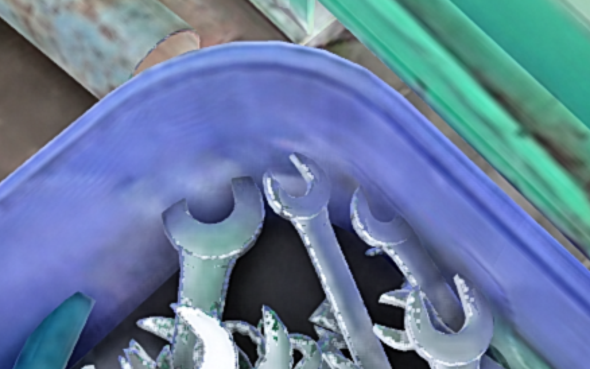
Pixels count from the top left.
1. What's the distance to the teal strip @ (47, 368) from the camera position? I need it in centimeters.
35.2
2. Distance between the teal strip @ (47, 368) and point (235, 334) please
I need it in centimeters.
6.9
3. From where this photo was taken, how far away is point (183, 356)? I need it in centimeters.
34.2
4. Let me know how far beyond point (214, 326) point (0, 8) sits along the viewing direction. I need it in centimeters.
10.0
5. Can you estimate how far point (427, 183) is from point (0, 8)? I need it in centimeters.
21.1
